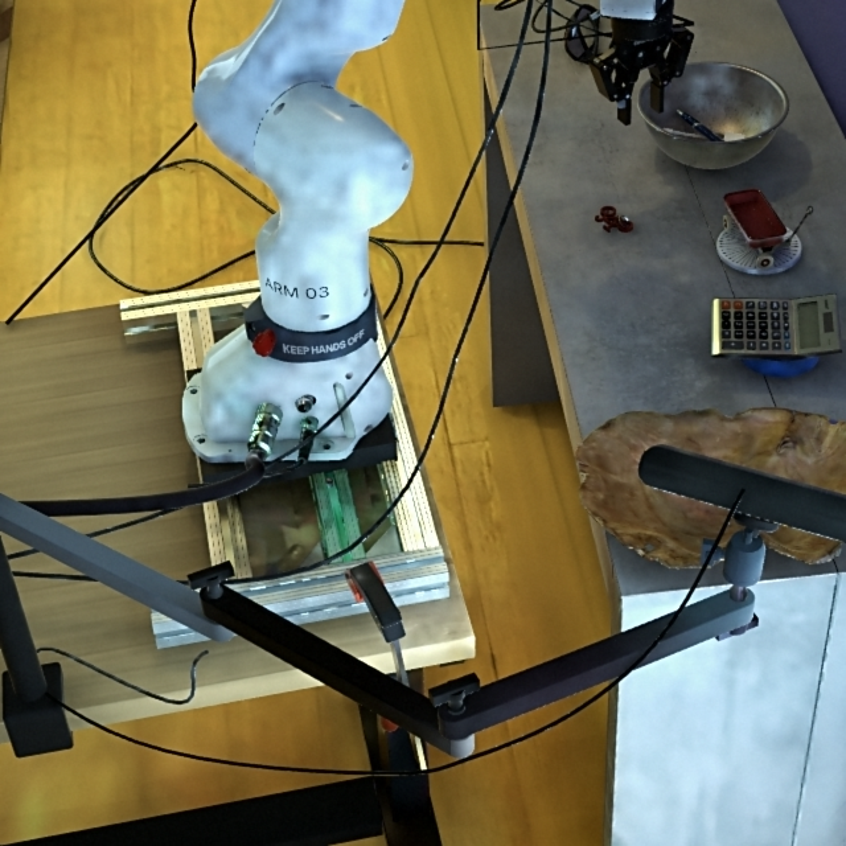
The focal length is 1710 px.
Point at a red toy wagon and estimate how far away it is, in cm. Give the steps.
Position in the image: (766, 226)
Endpoints: (724, 195), (791, 241)
Span in the image = sqrt((791 - 724)^2 + (241 - 195)^2) = 81 px
Real span: about 10.5 cm
Depth = focal length * real span / span in the image = 1710 * 10.5 / 81 = 221.7 cm
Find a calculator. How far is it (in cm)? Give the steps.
Position in the image: (795, 333)
Endpoints: (711, 330), (840, 326)
Span in the image = sqrt((840 - 711)^2 + (330 - 326)^2) = 129 px
Real span: about 14.5 cm
Depth = focal length * real span / span in the image = 1710 * 14.5 / 129 = 192.2 cm
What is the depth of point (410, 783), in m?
2.237
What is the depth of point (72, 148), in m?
3.752
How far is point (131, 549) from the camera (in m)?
1.766
